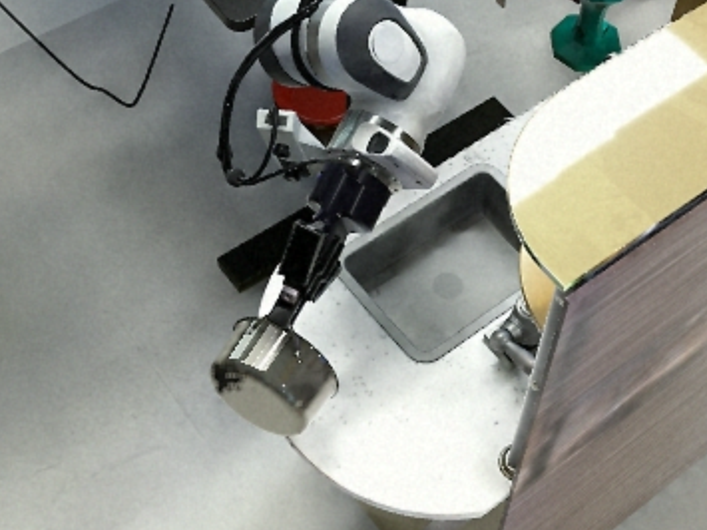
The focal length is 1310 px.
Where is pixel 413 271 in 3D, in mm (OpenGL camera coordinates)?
(74, -9, -1630)

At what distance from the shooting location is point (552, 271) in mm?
1057

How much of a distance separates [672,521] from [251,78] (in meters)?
1.096

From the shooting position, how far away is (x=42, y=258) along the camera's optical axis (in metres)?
2.227

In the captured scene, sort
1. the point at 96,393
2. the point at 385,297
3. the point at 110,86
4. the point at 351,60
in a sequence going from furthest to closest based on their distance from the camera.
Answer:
the point at 110,86 > the point at 96,393 > the point at 385,297 > the point at 351,60

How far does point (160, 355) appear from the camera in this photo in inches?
83.90

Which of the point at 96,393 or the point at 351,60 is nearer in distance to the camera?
the point at 351,60

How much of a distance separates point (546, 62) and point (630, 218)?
4.691 feet

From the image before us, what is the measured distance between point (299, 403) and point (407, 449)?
169 millimetres

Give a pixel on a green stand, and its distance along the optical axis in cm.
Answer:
(576,34), 244.6 cm

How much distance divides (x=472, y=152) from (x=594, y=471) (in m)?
0.423

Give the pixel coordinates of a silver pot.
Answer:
(299, 383)

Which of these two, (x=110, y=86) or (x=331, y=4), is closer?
(x=331, y=4)

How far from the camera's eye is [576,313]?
1089mm

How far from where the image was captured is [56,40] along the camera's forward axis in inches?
97.62

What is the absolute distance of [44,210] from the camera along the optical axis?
2.279 m

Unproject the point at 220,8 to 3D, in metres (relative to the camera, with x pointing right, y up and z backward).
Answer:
(-0.158, 0.304, -1.580)

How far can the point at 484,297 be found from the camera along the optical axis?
1611mm

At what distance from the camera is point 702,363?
60.60 inches
